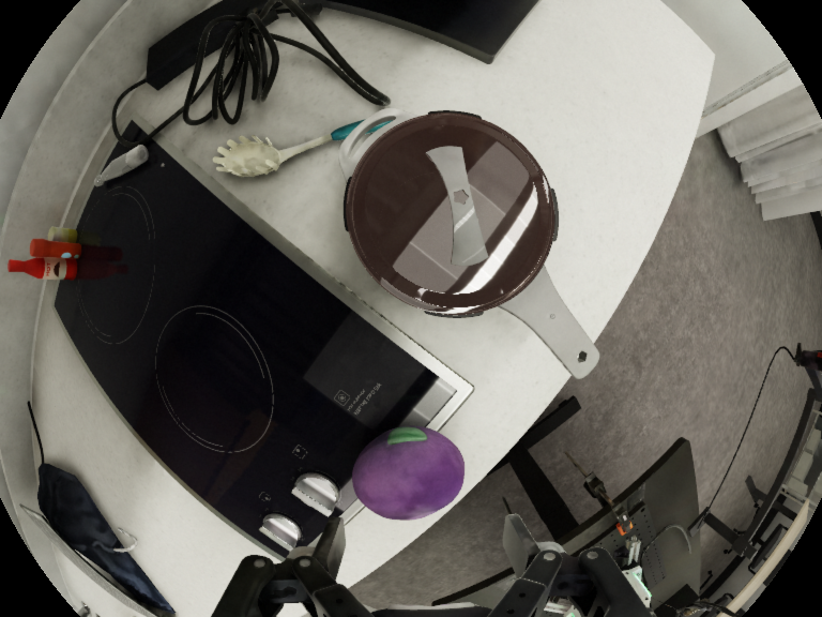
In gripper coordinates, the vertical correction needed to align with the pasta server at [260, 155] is 25.6 cm up.
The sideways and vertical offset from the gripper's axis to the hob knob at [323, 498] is 8.4 cm left and 4.2 cm down.
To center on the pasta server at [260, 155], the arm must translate left.
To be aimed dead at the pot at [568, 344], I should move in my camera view up.
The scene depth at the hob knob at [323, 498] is 23.2 cm.
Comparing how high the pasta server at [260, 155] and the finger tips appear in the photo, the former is higher.
